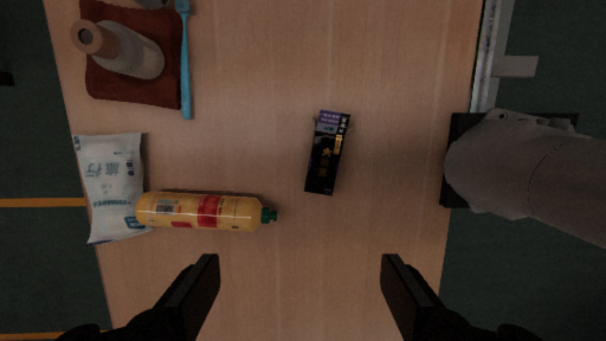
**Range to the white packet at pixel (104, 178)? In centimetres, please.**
39.1 cm

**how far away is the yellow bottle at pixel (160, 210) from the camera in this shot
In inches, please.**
15.0 in

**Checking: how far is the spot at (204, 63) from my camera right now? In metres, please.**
0.387 m

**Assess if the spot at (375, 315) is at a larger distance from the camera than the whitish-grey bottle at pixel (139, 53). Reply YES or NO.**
YES

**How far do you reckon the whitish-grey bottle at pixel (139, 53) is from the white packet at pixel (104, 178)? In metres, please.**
0.216 m

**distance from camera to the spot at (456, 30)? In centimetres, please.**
38.0 cm

